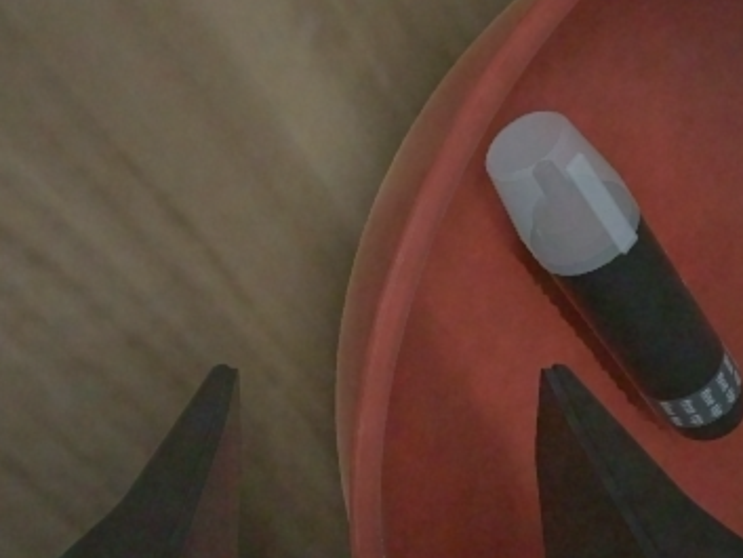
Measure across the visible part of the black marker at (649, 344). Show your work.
Real span ≈ 1.9 cm
Edge pixels: (618, 364), (702, 311)
Span in pixels = √((702 − 618)² + (364 − 311)²) = 99 px
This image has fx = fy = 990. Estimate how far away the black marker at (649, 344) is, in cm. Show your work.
Distance from the camera = focal length × real span ÷ span in pixels = 990 × 1.9 ÷ 99 = 19.0 cm
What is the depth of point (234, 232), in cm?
16.5
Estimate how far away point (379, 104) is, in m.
0.172
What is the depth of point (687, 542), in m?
0.077
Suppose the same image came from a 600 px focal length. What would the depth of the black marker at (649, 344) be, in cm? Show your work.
Distance from the camera = focal length × real span ÷ span in pixels = 600 × 1.9 ÷ 99 = 11.5 cm
